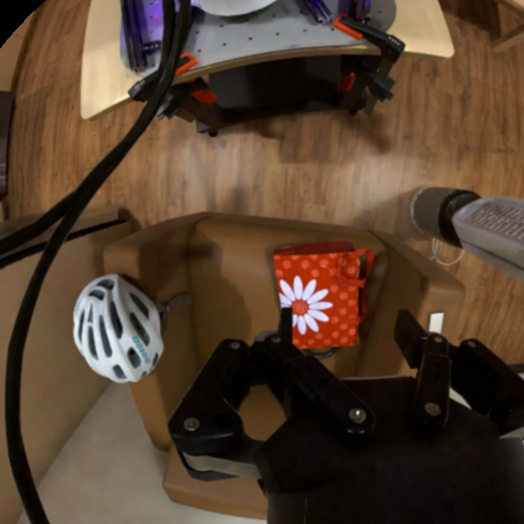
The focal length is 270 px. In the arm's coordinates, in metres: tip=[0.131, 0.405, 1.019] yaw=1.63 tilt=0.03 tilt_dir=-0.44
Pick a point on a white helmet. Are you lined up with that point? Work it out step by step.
White helmet: pixel (114, 353)
Where the gripper would land: (309, 207)
Offset right in the picture ≈ -0.363 m
Offset up in the picture ≈ -0.189 m
Picture right, in the arm's axes = (cos(yaw), sin(yaw)) = (cos(1.63), sin(1.63)) = (-0.059, 0.998)
Picture up, in the arm's axes = (-sin(yaw), cos(yaw)) = (-0.998, -0.059)
Move = offset right × picture right + offset up × picture up = -0.363 × (-0.059, 0.998) + (-0.189) × (-0.998, -0.059) = (0.210, -0.351) m
Target = tip + move = (0.131, 0.405) + (0.210, -0.351) = (0.341, 0.054) m
Distance to move = √(0.210² + (-0.351)²) = 0.409 m
Lined up (within 0.02 m)? 0.409 ≥ 0.02, so no
